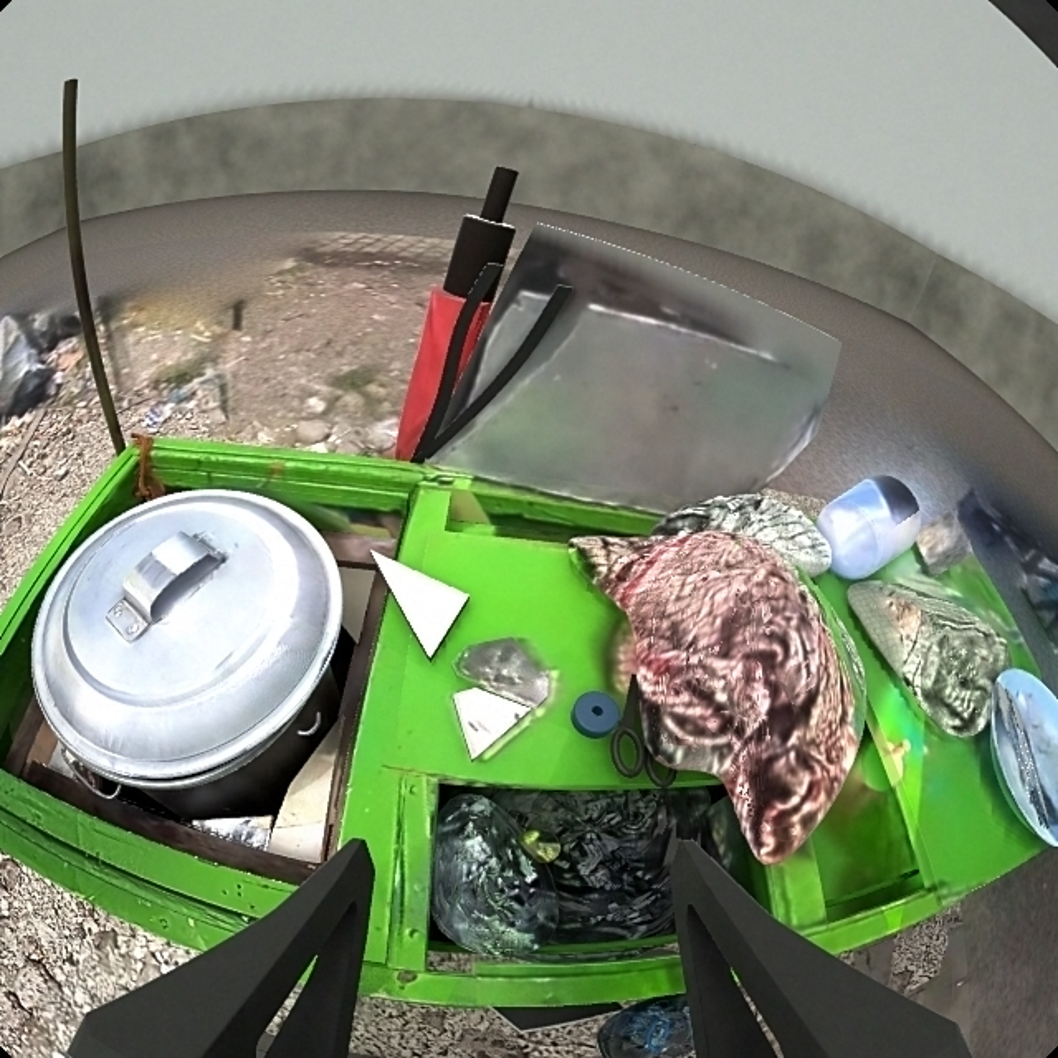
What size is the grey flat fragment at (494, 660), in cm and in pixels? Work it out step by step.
Real size ≈ 6.3 cm
Endpoints: (463, 648), (548, 683)
Size in pixels = √((548 - 463)² + (683 - 648)²) = 92 px
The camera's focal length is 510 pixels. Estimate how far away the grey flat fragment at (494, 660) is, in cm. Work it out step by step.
Depth = focal length · real size / size in pixels = 510 · 6.3 / 92 = 34.9 cm
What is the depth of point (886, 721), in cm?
34.2
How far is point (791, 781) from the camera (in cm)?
26.5
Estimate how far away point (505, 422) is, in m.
0.501
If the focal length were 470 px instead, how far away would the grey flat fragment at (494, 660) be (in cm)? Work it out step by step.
Depth = focal length · real size / size in pixels = 470 · 6.3 / 92 = 32.2 cm
